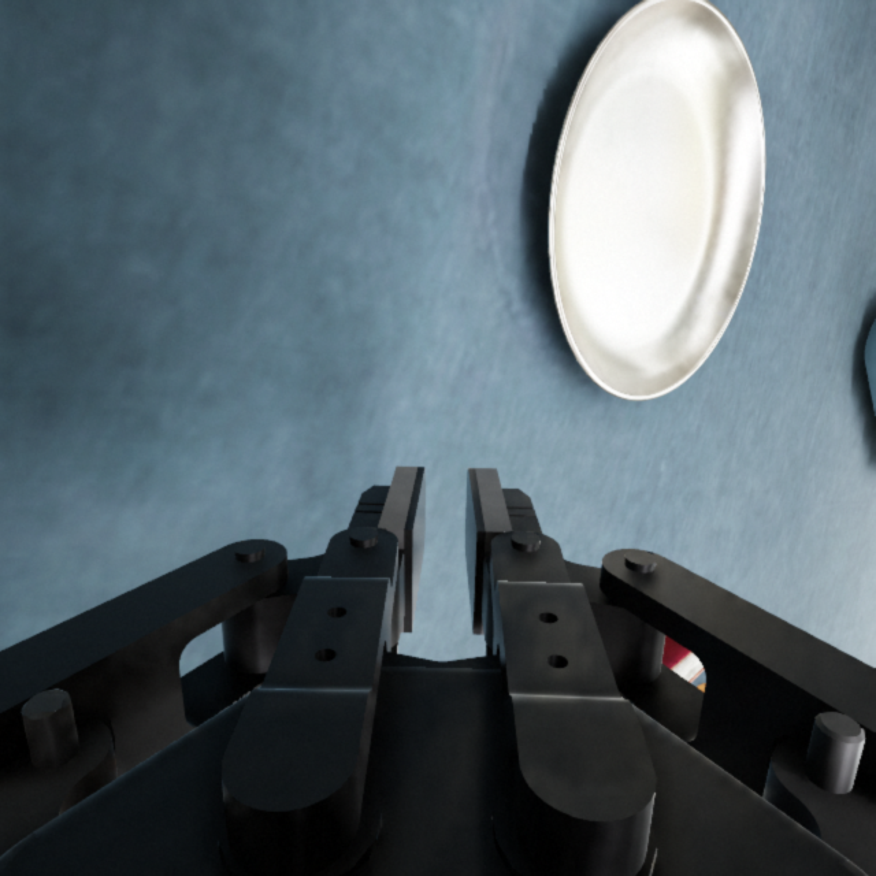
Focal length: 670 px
In my own camera frame, to point at the silver saucer @ (643, 263) I have to go up.
To be level with the surface at (654, 199), the gripper must still advance 13.5 cm.
The silver saucer @ (643, 263) lies to the gripper's right.
To bring the jaws onto the surface at (741, 70) vertically in the wrist view, the gripper should travel 12.0 cm up.
The remaining forward travel before the fingers are even with the silver saucer @ (643, 263) is 13.3 cm.
From where the picture was taken, the surface at (579, 253) is about 23.9 cm away.
Along its own axes, the gripper should go toward the surface at (579, 253) by 4.6 cm to the right and 5.4 cm up.
